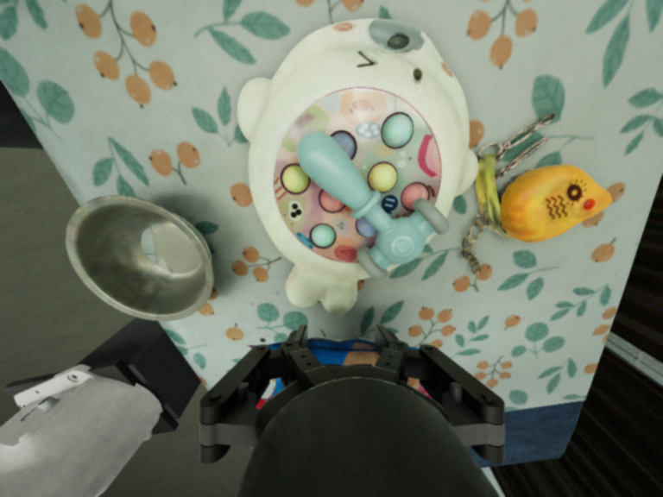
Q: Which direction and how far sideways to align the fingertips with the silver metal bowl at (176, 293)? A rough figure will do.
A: Approximately 19 cm to the left.
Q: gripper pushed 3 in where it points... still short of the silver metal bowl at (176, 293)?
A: no
